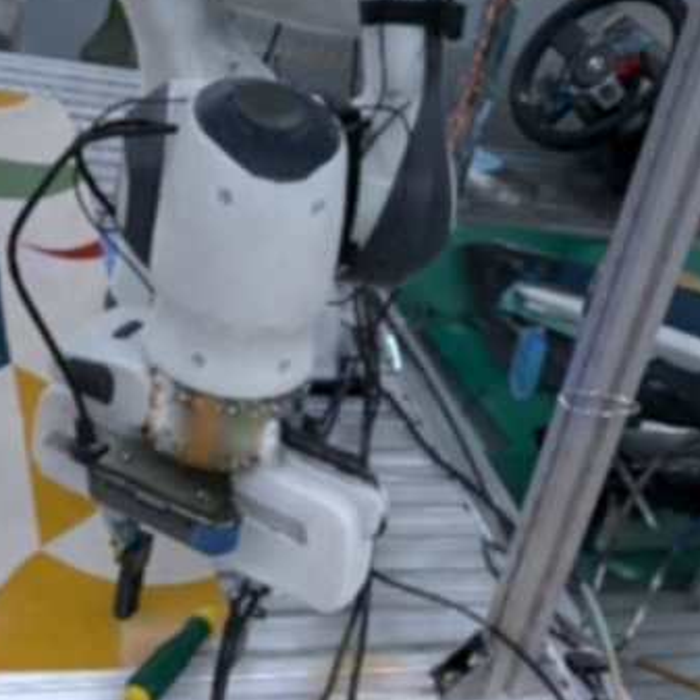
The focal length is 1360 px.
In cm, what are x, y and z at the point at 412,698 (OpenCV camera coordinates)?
(3.9, 22.0, 84.5)

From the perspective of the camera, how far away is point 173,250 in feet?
2.15

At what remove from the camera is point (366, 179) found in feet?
2.40

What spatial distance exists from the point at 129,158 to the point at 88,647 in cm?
30.4

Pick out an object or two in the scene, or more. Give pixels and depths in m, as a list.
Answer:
- steering wheel [620, 75]: 1.796 m
- screwdriver [154, 669]: 0.790 m

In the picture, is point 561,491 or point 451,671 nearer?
point 561,491

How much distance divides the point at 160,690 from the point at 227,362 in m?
0.23

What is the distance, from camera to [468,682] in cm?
84.3

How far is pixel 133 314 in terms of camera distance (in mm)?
760

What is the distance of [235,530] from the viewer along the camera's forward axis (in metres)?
0.70

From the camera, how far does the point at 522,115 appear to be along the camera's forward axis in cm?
185.6

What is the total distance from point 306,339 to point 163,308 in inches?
2.81

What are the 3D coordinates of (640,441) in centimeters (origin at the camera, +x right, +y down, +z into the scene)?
(23.8, 7.4, 110.1)

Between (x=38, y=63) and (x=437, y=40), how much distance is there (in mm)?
1068

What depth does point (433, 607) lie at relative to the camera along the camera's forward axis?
0.94 meters

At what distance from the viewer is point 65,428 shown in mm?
766
